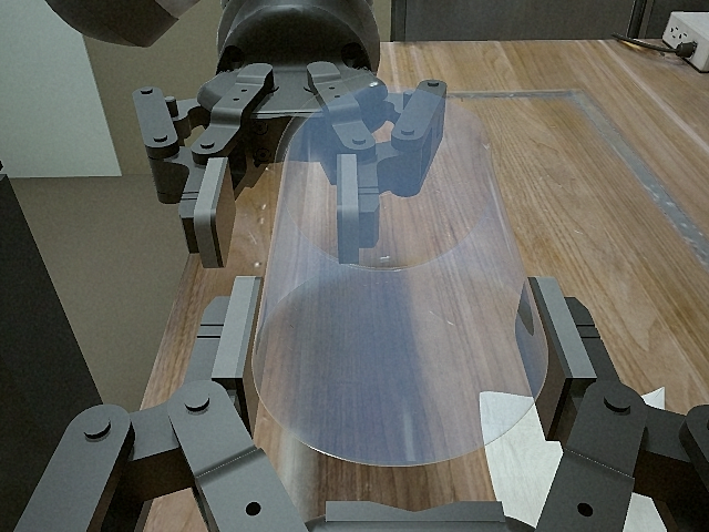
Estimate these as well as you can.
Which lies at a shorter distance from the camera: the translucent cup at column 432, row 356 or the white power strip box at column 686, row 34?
the translucent cup

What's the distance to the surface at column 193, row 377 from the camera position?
0.133 metres

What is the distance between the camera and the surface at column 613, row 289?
0.505 metres

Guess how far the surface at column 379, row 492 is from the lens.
0.363 metres

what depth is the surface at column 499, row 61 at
0.918 metres

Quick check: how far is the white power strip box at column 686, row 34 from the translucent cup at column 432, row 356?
0.980 metres

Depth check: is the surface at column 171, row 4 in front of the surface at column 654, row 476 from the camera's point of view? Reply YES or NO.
NO

